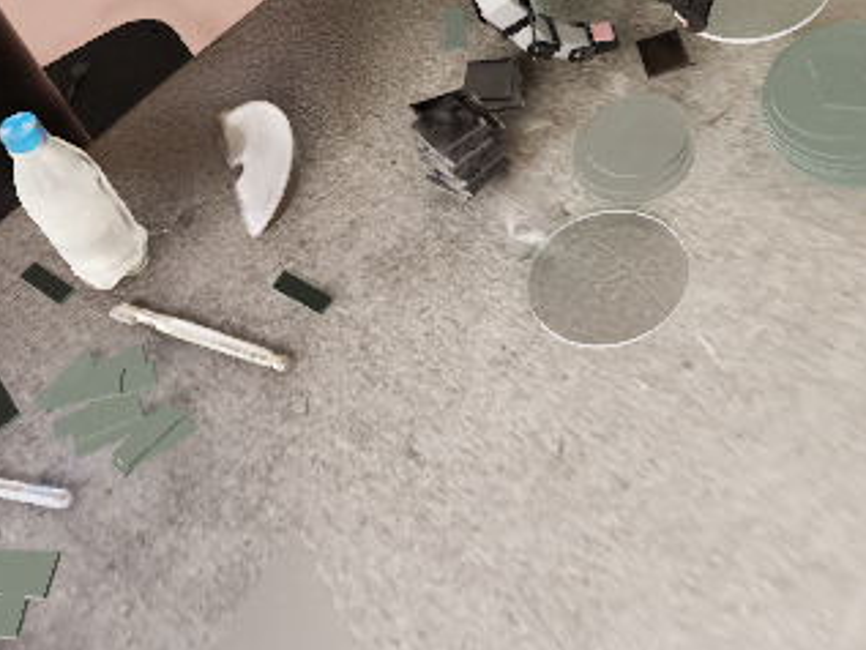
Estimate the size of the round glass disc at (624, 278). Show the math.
Real size ~ 14.7 cm
Opposite edges: (527, 278), (688, 278)
Size in the image = 688 - 527 = 161 px
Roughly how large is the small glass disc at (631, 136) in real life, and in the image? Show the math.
Real size ~ 9.9 cm
Opposite edges: (585, 136), (688, 136)
Size in the image = 688 - 585 = 103 px
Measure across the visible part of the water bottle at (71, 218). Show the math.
Real size ~ 7.1 cm
Opposite edges: (47, 237), (112, 188)
Size in the image = sqrt((112 - 47)**2 + (237 - 188)**2) = 81 px
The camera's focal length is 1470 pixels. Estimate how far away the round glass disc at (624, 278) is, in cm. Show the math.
Depth = focal length * real size / size in the image = 1470 * 14.7 / 161 = 134.2 cm
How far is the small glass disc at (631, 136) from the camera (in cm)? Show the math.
Depth = focal length * real size / size in the image = 1470 * 9.9 / 103 = 141.3 cm
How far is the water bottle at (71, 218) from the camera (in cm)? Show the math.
Depth = focal length * real size / size in the image = 1470 * 7.1 / 81 = 128.9 cm
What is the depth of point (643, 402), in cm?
123.2
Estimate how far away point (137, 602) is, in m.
1.191
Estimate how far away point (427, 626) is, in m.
1.139
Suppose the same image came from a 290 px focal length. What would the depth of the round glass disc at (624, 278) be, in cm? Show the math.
Depth = focal length * real size / size in the image = 290 * 14.7 / 161 = 26.5 cm
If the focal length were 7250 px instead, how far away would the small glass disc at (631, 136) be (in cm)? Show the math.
Depth = focal length * real size / size in the image = 7250 * 9.9 / 103 = 696.8 cm
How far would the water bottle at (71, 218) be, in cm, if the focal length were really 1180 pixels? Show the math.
Depth = focal length * real size / size in the image = 1180 * 7.1 / 81 = 103.4 cm
